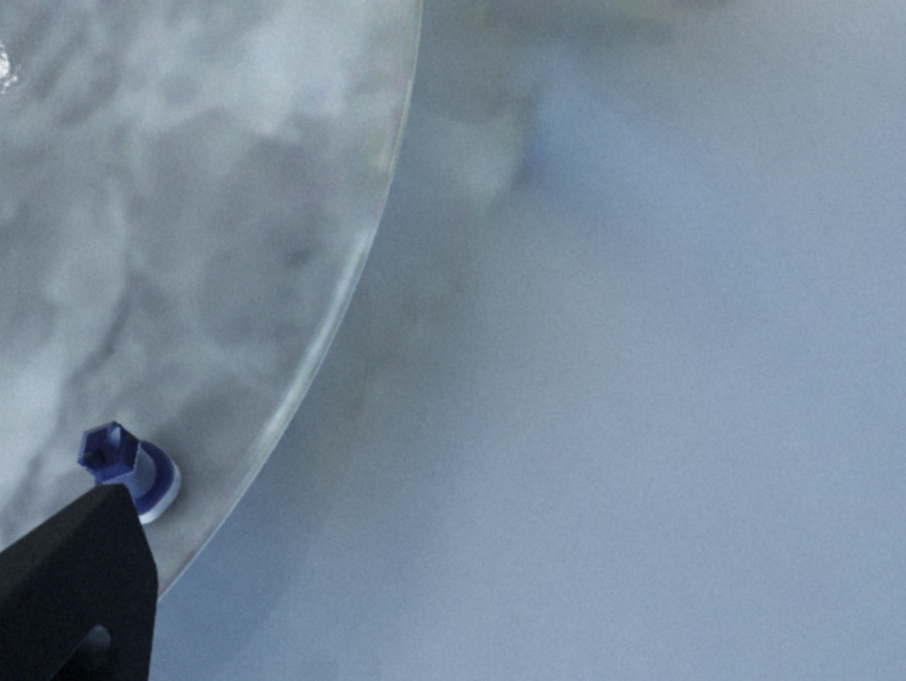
<question>How far is it, along the gripper's heading, from the fingertips to the point at 166,466? In cm, please. A rough figure will do. Number only.</question>
<answer>27</answer>
<question>Tell me whether the point at 166,466 is left or right of the end effector.</question>
<answer>left</answer>
<question>Sideways move to line up with the point at 147,501, please. In cm, please. A rough figure will do. Number only. Use signs: + is right.</question>
<answer>-15</answer>
